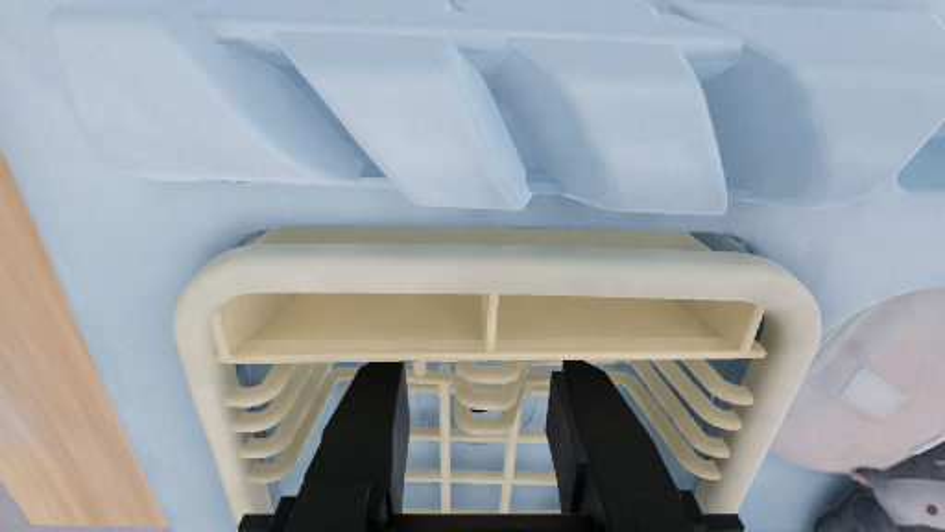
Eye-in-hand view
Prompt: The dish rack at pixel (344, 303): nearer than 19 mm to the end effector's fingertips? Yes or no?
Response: No.

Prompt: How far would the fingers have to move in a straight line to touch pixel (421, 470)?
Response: 87 mm.

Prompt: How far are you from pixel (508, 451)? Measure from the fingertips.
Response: 69 mm.

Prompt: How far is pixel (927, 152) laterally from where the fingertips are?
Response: 103 mm to the right.

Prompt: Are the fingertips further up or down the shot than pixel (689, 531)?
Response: Up.

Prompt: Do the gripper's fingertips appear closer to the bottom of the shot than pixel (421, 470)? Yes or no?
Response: No.

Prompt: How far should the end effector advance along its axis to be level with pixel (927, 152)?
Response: 14 mm.

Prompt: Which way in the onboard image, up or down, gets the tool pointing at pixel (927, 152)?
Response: Up.

